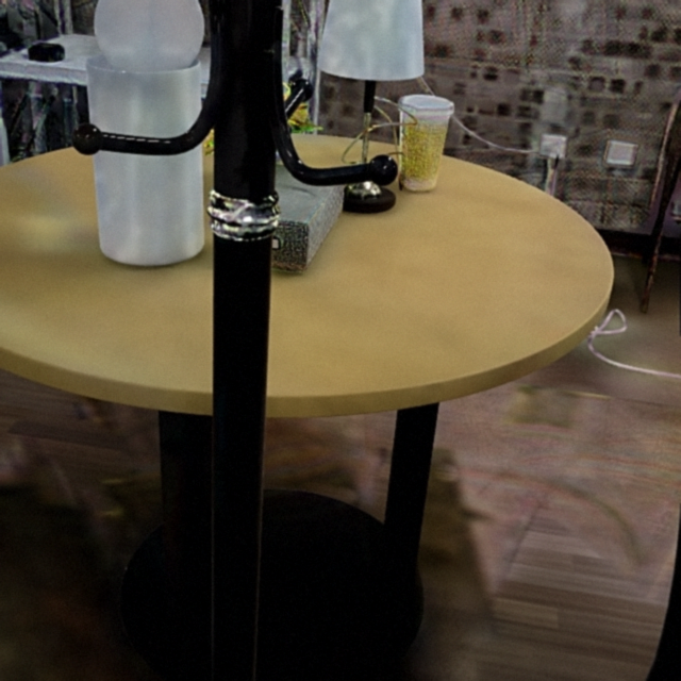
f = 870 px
Q1. Determine whether the table lamp at <376, 47> is positioned at a distance of less than 0.76 m from the camera. Return a boolean.
A1. False

Q2. Judging from the image, how far is the table lamp at <376, 47> from the spot at pixel <619, 618>? Measure in m. Reply in plain English.
A2. The table lamp at <376, 47> and the spot at pixel <619, 618> sit about 1.18 m from each other.

Q3. Which is the far one, the black coat stand at <243, 59> or the spot at pixel <337, 228>? Reply in plain English.
A3. Of the black coat stand at <243, 59> and the spot at pixel <337, 228>, the more distant from the viewpoint is the spot at pixel <337, 228>.

